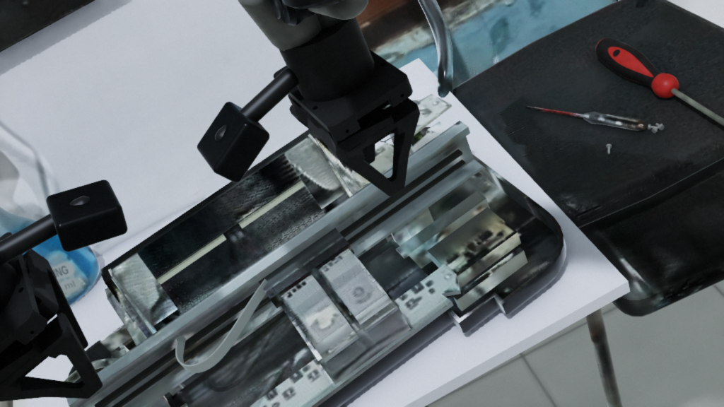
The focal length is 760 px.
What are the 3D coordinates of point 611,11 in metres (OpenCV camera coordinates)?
(0.306, -0.236, 0.938)

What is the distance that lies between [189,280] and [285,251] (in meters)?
0.122

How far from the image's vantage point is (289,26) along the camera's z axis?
0.476m

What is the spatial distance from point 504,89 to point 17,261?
0.587 m

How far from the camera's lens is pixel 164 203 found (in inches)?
36.45

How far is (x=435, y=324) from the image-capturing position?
660 mm

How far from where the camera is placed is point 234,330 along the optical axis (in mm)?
641

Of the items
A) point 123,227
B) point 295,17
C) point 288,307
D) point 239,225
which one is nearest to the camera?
point 295,17

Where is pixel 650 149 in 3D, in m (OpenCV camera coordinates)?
(0.286, -0.054, 0.759)

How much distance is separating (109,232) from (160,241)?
230 millimetres

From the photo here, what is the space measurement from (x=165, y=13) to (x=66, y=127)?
0.560 ft

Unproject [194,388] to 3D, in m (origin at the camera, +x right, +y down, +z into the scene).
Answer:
(-0.152, 0.167, 0.691)

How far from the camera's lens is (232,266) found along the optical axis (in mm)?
735

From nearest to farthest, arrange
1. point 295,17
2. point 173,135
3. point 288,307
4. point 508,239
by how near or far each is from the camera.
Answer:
point 295,17, point 288,307, point 508,239, point 173,135

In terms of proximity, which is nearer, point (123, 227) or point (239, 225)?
point (123, 227)

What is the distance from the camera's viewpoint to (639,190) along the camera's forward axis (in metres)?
0.745

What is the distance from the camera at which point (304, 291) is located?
0.645m

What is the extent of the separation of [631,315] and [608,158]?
15.8cm

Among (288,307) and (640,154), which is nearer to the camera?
(288,307)

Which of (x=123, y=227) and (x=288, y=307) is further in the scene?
(x=288, y=307)

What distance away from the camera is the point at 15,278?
49.4 centimetres

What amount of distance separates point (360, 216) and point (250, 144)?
8.16 inches

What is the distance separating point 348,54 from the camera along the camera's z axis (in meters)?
0.506
